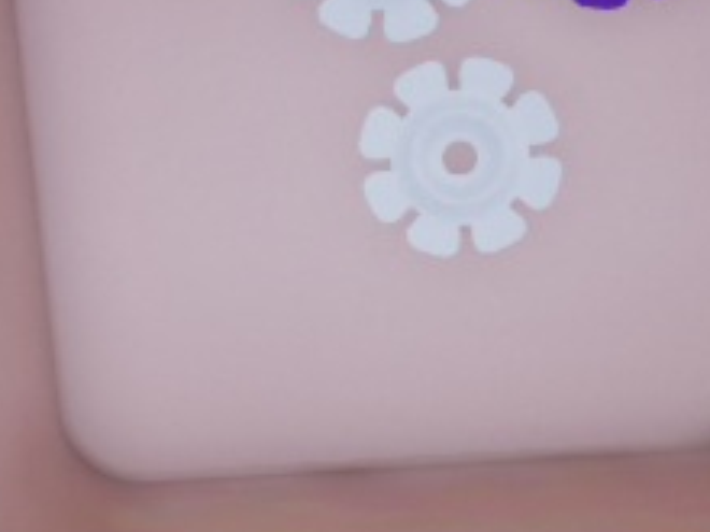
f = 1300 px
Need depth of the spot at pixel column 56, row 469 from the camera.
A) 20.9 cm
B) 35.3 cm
A) 20.9 cm
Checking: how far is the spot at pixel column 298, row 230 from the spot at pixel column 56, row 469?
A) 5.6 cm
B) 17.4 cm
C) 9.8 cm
A) 5.6 cm
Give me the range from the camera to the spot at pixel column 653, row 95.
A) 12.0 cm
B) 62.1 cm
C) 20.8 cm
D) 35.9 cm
C) 20.8 cm
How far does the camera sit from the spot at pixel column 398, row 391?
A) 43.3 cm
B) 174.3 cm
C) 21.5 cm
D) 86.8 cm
C) 21.5 cm
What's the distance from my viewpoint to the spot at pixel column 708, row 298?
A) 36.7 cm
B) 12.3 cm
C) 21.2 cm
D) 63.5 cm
C) 21.2 cm
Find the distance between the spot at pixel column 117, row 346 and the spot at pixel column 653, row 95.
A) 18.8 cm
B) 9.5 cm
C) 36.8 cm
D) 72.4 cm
B) 9.5 cm
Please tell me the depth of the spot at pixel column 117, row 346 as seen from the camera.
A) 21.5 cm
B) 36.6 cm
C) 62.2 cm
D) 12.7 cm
A) 21.5 cm
